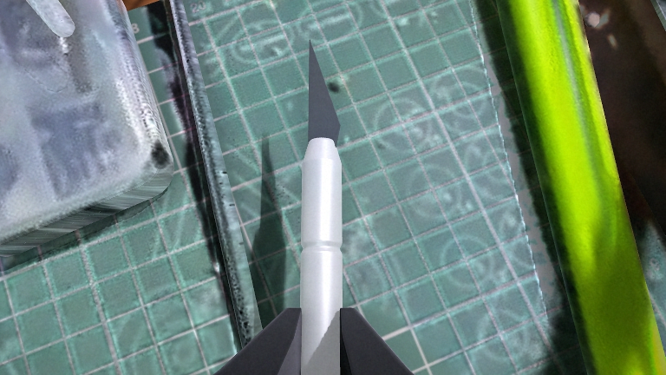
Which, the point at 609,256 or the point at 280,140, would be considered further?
the point at 280,140

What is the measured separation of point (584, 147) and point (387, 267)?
5.5 cm

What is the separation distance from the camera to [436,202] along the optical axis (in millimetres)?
132

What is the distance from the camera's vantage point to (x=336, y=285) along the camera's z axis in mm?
93

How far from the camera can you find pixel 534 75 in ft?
0.41

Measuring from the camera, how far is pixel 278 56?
140mm

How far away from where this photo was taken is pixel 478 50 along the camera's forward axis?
14.2cm

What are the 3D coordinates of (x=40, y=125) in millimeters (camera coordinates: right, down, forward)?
(-70, -15, 121)

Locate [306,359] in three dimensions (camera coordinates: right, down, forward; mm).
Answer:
(-5, 30, 89)

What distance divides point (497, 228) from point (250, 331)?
6.7 centimetres

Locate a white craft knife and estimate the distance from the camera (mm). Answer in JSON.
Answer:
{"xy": [321, 312], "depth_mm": 91}

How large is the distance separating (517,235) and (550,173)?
1.8cm

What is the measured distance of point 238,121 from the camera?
13.6cm

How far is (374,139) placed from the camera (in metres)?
0.14

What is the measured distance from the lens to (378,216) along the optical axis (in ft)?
0.43

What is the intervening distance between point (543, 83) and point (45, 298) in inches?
5.24

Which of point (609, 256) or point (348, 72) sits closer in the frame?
point (609, 256)

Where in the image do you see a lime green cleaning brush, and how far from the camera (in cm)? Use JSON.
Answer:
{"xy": [576, 108], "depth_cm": 12.0}
